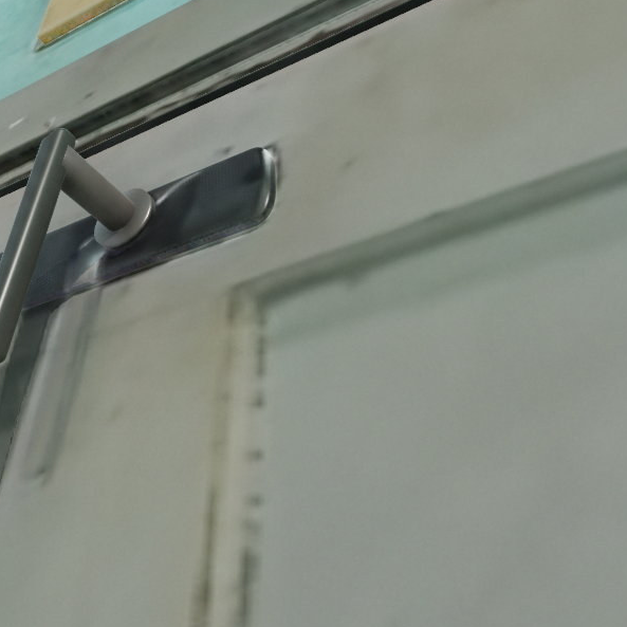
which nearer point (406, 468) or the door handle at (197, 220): point (406, 468)
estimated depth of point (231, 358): 253mm
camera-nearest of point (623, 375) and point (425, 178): point (623, 375)
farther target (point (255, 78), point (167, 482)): point (255, 78)
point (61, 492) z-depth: 260mm
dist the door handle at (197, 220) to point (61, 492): 96mm
